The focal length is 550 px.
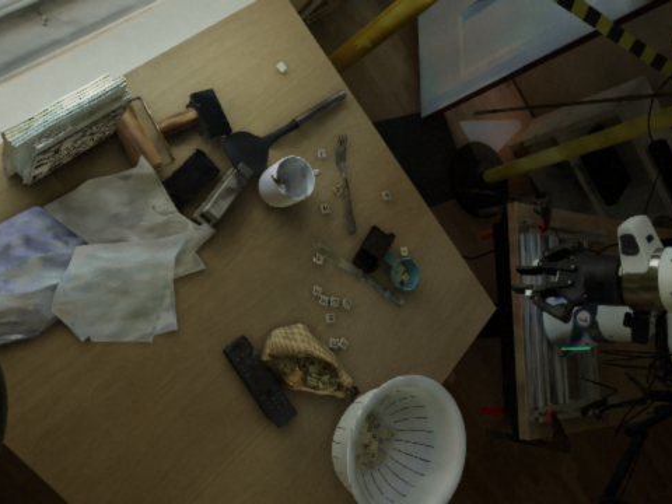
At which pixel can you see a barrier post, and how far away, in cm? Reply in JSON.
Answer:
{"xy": [367, 37], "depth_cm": 151.5}

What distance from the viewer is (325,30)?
2.142 metres

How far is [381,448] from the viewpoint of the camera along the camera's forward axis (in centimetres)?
112.0

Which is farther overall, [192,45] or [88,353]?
[192,45]

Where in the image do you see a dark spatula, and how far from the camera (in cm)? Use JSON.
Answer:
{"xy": [245, 149], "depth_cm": 104.7}

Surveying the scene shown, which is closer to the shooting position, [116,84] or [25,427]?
[116,84]

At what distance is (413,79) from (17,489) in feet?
6.579

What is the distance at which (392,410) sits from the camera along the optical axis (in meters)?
1.135

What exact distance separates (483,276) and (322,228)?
148.6 centimetres

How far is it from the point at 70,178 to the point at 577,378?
1.322 meters

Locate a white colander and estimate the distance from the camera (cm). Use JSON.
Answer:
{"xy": [454, 441], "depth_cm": 105.0}

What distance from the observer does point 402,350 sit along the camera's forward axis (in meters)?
1.201

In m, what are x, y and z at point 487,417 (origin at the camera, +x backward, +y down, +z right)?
(-2.352, 0.718, 0.658)

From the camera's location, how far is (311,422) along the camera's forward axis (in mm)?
1067

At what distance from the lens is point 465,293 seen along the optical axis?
4.330ft

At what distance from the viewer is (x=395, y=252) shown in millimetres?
1225

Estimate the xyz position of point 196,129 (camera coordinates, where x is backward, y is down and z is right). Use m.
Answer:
(-1.023, -0.226, -0.257)

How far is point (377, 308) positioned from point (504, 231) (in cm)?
49.8

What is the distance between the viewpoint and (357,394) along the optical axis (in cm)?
108.8

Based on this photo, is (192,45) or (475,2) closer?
(192,45)
